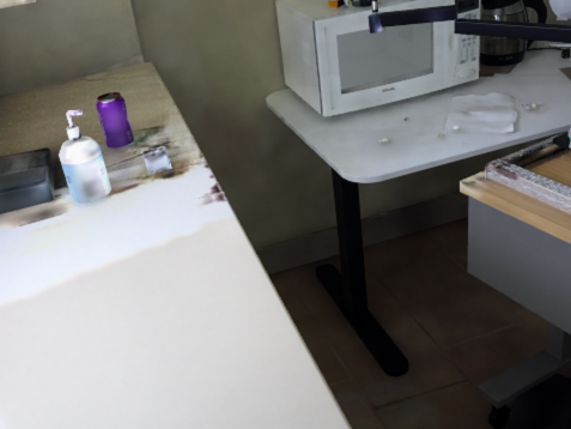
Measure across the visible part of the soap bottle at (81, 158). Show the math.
Real size: about 17.9 cm
Edges: (68, 111), (93, 201)
Apparent size = sqrt((93 - 68)^2 + (201 - 111)^2) = 93 px
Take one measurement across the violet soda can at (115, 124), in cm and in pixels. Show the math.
Real size: about 12.6 cm
Edges: (108, 93), (121, 147)
Apparent size = sqrt((121 - 108)^2 + (147 - 93)^2) = 56 px
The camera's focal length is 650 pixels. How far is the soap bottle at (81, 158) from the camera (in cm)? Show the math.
Depth = focal length * real size / apparent size = 650 * 17.9 / 93 = 125.1 cm
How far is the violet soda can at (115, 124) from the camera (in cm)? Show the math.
Depth = focal length * real size / apparent size = 650 * 12.6 / 56 = 146.2 cm
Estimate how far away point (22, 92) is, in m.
2.057
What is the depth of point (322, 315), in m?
2.359
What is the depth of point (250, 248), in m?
1.038
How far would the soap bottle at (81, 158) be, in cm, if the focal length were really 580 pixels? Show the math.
Depth = focal length * real size / apparent size = 580 * 17.9 / 93 = 111.6 cm
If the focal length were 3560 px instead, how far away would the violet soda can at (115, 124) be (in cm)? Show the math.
Depth = focal length * real size / apparent size = 3560 * 12.6 / 56 = 801.0 cm
